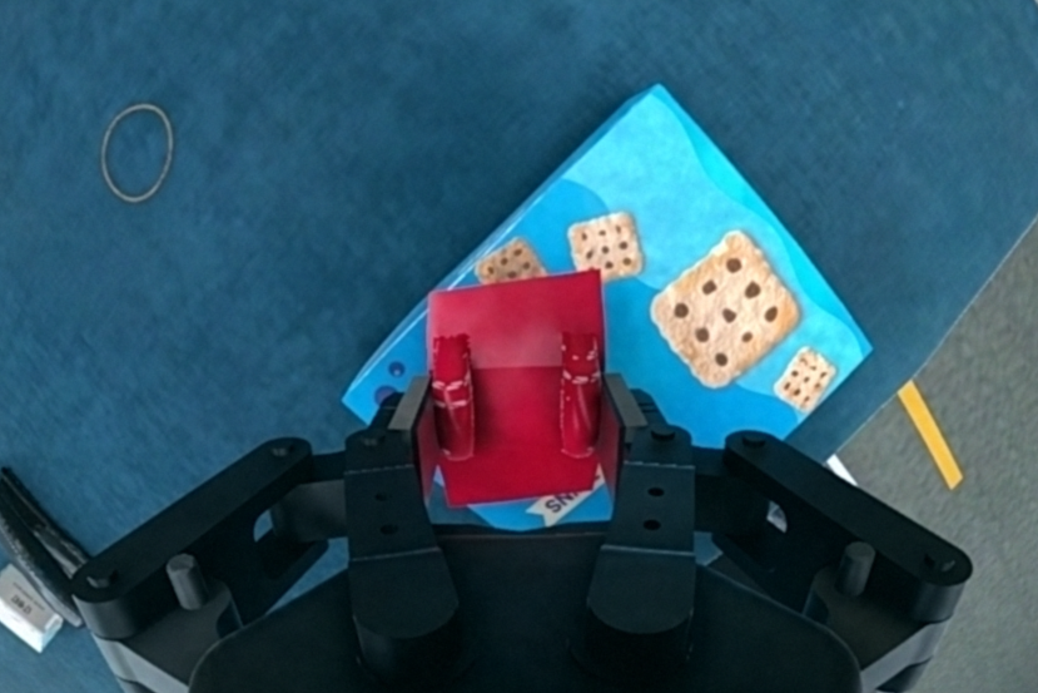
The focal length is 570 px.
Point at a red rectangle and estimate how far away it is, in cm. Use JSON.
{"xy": [491, 407], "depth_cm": 15.5}
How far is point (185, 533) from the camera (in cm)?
7.3
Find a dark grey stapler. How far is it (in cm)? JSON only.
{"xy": [51, 579], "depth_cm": 23.1}
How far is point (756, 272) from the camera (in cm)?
19.5
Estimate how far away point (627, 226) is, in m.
0.191
